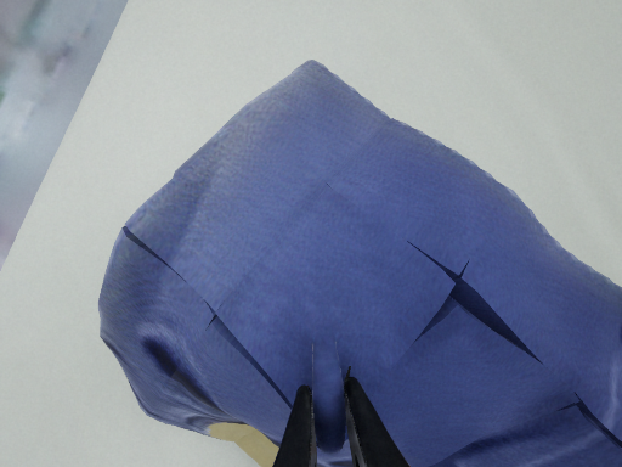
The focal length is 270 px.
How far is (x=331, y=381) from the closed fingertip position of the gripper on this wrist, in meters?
0.01

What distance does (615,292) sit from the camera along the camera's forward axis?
0.12 meters

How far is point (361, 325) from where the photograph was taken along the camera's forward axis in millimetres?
103

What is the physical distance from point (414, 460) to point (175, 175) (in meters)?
0.19

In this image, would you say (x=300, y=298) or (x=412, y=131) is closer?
(x=300, y=298)

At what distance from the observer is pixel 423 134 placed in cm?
13.4

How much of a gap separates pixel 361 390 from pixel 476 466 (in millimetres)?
121

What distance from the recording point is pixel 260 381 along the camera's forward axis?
116 millimetres

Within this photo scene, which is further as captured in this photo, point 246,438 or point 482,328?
point 246,438

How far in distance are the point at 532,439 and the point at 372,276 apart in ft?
0.34

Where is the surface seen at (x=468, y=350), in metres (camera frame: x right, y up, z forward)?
(0.061, -0.046, 0.104)

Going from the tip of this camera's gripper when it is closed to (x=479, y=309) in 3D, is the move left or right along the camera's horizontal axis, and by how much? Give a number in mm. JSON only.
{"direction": "right", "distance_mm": 65}

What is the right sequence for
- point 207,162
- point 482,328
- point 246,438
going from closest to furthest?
point 482,328
point 207,162
point 246,438

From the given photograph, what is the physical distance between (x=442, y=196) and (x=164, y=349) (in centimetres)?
16.1

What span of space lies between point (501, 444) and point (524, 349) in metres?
0.06

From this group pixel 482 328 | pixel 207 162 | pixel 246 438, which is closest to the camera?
pixel 482 328

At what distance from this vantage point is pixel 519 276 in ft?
0.37

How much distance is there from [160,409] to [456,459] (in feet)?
0.59

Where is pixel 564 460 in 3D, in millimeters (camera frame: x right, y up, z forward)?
(110, -99, 116)

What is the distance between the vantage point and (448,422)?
124 mm

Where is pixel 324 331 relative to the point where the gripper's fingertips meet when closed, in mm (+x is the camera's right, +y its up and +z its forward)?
(-1, 19, 6)

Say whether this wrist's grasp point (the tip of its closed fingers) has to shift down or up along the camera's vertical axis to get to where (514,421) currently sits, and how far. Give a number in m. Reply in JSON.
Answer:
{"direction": "down", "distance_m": 0.031}

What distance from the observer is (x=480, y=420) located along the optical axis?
12.3cm

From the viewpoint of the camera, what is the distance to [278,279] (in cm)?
11.7

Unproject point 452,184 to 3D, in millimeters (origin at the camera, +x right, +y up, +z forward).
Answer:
(64, 22, 121)

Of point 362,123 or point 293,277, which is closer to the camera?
point 293,277

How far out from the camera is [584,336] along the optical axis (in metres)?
0.12
